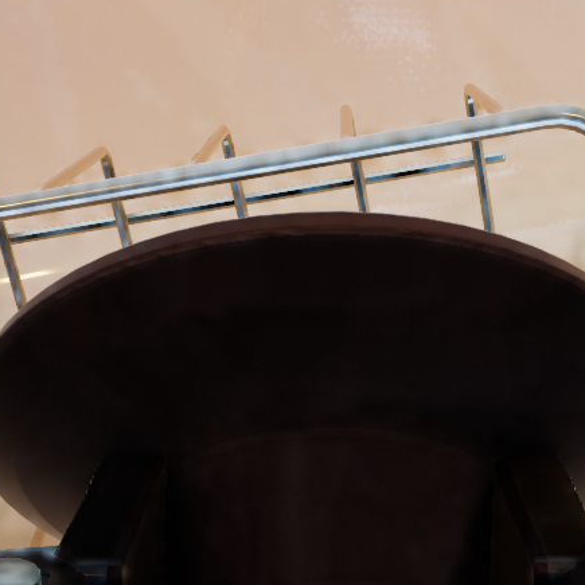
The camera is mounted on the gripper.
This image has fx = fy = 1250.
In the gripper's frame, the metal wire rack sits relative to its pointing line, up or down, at 4.2 cm up.
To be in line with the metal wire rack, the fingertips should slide 0.8 cm to the right.
